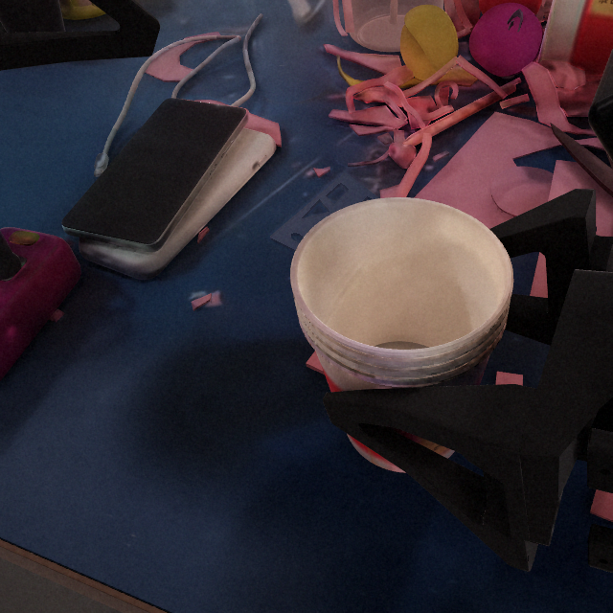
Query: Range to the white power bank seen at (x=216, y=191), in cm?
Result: 42.2 centimeters
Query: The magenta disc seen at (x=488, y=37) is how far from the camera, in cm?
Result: 48.9 centimeters
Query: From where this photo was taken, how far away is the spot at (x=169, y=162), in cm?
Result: 43.3 centimeters
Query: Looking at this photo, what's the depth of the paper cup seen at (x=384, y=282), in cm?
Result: 25.5 centimeters
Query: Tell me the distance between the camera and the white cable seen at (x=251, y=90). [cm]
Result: 51.4 centimeters
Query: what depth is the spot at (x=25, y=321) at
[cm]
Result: 35.4 centimeters
